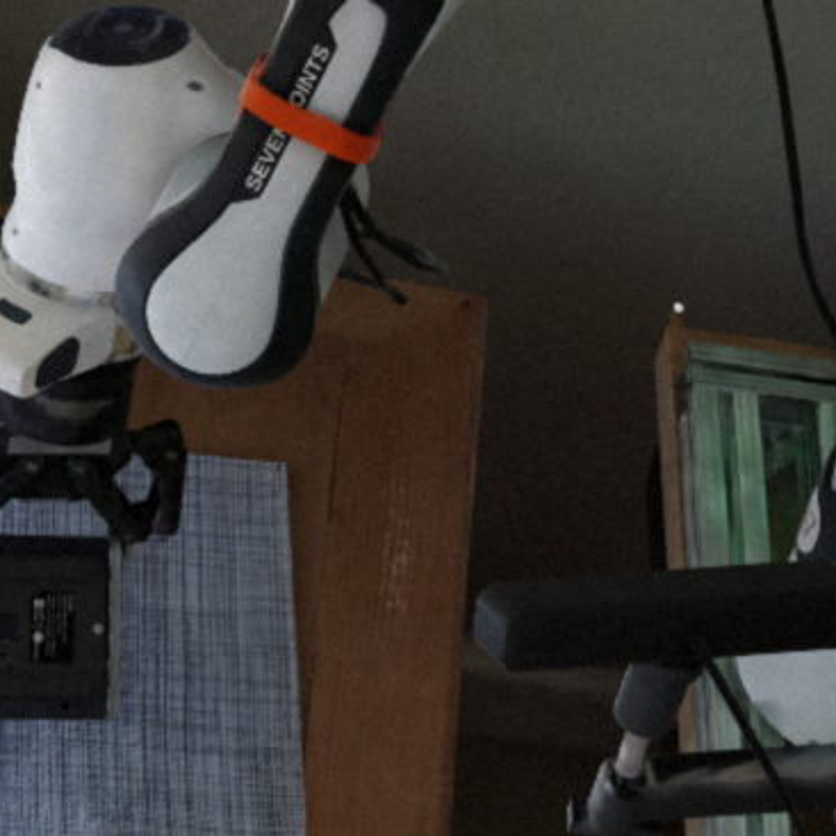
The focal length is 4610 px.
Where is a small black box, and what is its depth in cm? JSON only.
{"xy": [44, 645], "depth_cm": 245.0}
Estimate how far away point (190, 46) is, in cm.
228.6
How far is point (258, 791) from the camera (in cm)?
253.6
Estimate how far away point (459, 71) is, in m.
3.051
